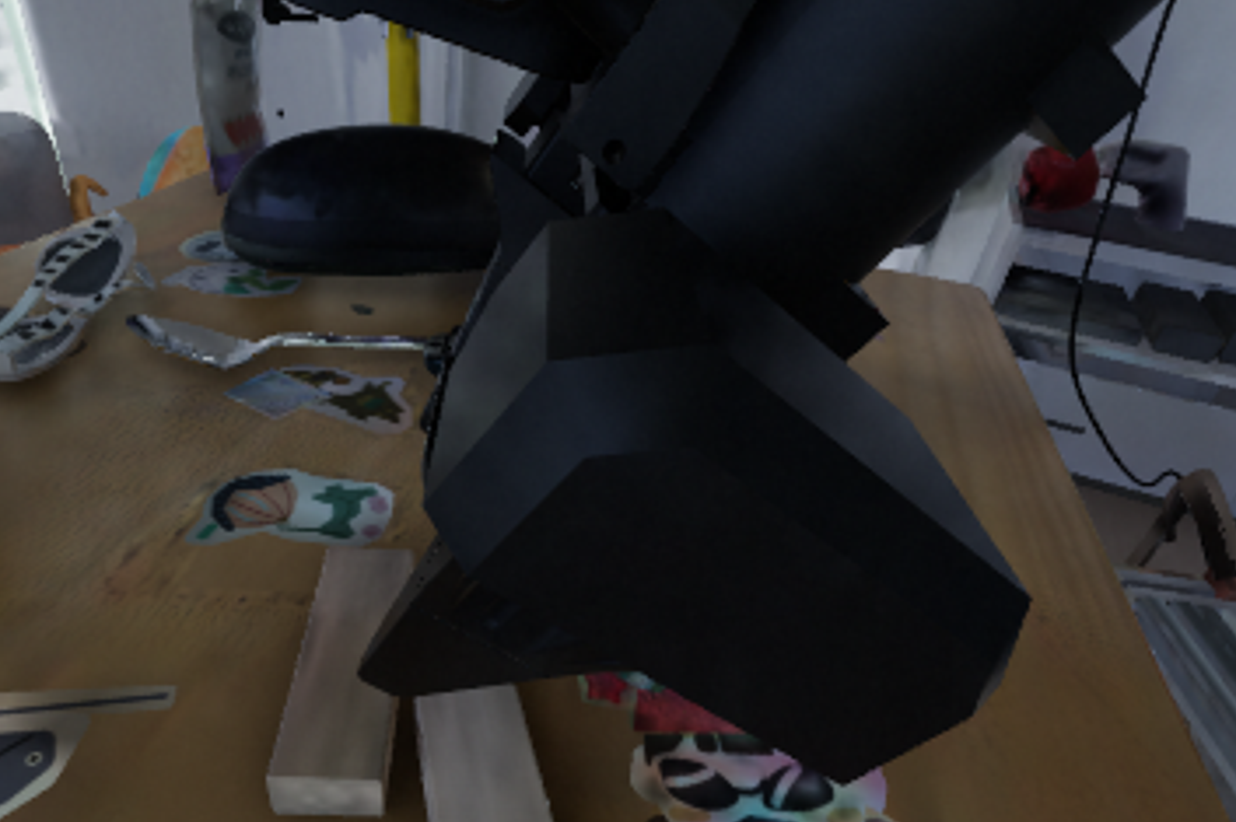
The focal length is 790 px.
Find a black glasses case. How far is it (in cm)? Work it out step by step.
Pixel: (407, 180)
Edges: (360, 125), (360, 276)
Apparent size = 276 − 125 = 151 px
Physical size ≈ 7.1 cm
Distance from the camera = focal length × physical size / apparent size = 790 × 7.1 / 151 = 37.1 cm
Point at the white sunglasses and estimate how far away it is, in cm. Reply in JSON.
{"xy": [96, 271], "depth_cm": 36.7}
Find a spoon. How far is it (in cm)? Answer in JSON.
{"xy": [208, 341], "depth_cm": 33.5}
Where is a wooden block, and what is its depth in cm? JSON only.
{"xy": [474, 739], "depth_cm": 17.8}
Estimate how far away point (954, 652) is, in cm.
7.3
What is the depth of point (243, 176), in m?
0.381
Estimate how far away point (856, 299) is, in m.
0.124
